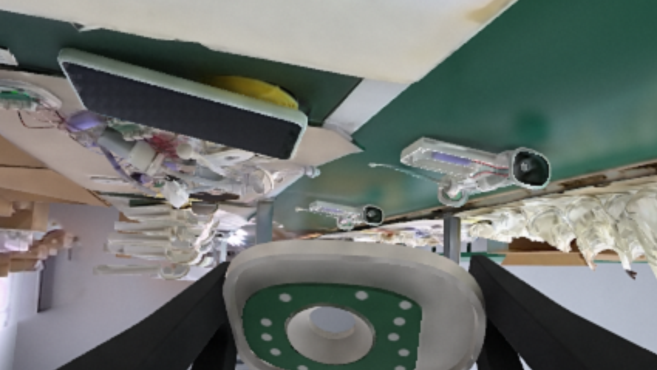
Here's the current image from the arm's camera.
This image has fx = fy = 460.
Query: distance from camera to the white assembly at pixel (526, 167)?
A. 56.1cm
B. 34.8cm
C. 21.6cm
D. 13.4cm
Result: A.
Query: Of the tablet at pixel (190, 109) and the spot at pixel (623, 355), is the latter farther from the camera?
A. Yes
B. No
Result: B.
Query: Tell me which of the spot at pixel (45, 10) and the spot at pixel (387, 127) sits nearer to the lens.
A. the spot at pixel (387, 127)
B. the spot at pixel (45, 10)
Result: B.
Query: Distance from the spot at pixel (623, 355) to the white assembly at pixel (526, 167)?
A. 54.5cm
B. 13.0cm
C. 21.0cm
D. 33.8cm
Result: A.
